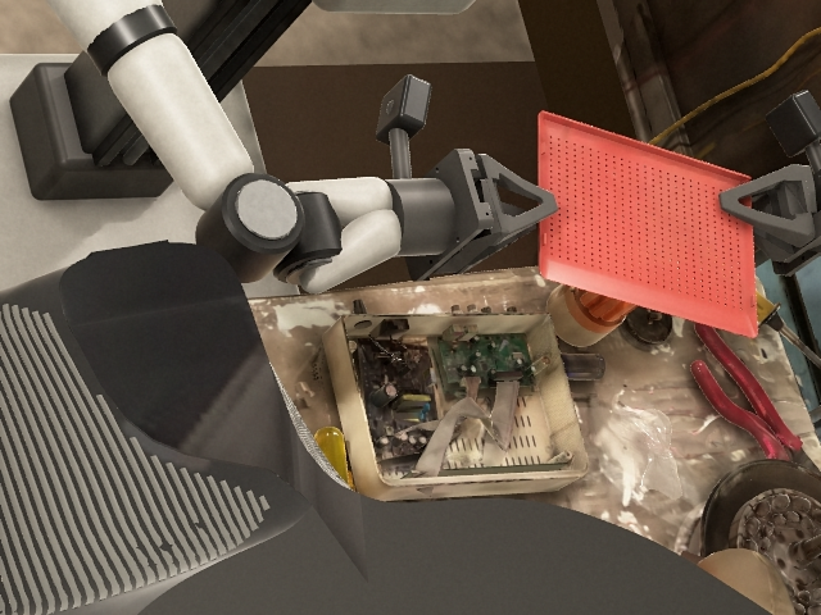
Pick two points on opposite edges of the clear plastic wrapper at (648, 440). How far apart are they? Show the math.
Actual size ≈ 7.2 cm
Edges: (644, 411), (657, 490)
Size in the image = sqrt((657 - 644)^2 + (490 - 411)^2) = 80 px
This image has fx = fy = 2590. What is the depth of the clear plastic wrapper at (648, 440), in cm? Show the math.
Distance from the camera = focal length * actual size / size in the image = 2590 * 7.2 / 80 = 233.1 cm
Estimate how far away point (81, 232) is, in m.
2.787
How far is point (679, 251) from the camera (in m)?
2.031
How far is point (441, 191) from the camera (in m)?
1.898
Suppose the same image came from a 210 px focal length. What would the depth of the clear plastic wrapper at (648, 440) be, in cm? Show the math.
Distance from the camera = focal length * actual size / size in the image = 210 * 7.2 / 80 = 18.9 cm
